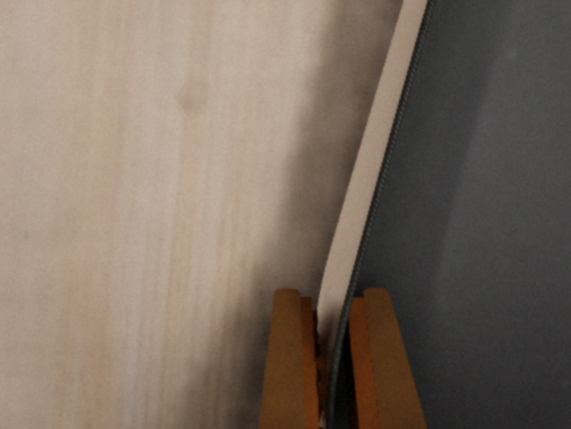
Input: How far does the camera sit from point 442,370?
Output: 163 millimeters
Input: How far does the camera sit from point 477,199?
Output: 156 millimeters
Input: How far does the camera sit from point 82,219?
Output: 169 millimeters
